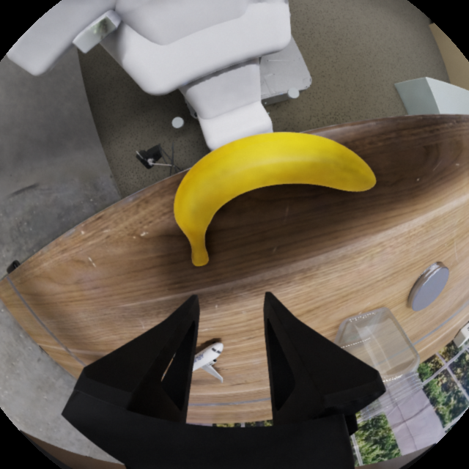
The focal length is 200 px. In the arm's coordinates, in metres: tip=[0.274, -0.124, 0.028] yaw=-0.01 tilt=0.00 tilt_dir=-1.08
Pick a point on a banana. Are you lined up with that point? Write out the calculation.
Banana: at (289, 157)
Going straight down, the gripper lands at: (233, 244)
Offset right in the picture ≈ 0.032 m
Offset up in the picture ≈ 0.075 m
Picture right, in the arm's axes = (cos(yaw), sin(yaw)) = (cos(-0.01), sin(-0.01)) = (1.000, -0.010)
Picture up, in the arm's axes = (-sin(yaw), cos(yaw)) = (0.010, 1.000)
Move = offset right × picture right + offset up × picture up = 0.032 × (1.000, -0.010) + 0.075 × (0.010, 1.000) = (0.033, 0.075) m
Goal = tip + move = (0.274, -0.124) + (0.033, 0.075) = (0.307, -0.049) m
Length of the move = √(0.033² + 0.075²) = 0.082 m
Lined up (within 0.02 m)? 0.082 ≥ 0.02, so no
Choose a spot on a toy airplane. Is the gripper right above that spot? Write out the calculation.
Toy airplane: at (209, 356)
Going straight down, the gripper lands at: (233, 244)
Offset right in the picture ≈ -0.028 m
Offset up in the picture ≈ -0.144 m
Picture right, in the arm's axes = (cos(yaw), sin(yaw)) = (cos(-0.01), sin(-0.01)) = (1.000, -0.010)
Picture up, in the arm's axes = (-sin(yaw), cos(yaw)) = (0.010, 1.000)
Move = offset right × picture right + offset up × picture up = -0.028 × (1.000, -0.010) + (-0.144) × (0.010, 1.000) = (-0.029, -0.144) m
Goal = tip + move = (0.274, -0.124) + (-0.029, -0.144) = (0.245, -0.268) m
Length of the move = √((-0.029)² + (-0.144)²) = 0.147 m
Lined up (within 0.02 m)? 0.147 ≥ 0.02, so no
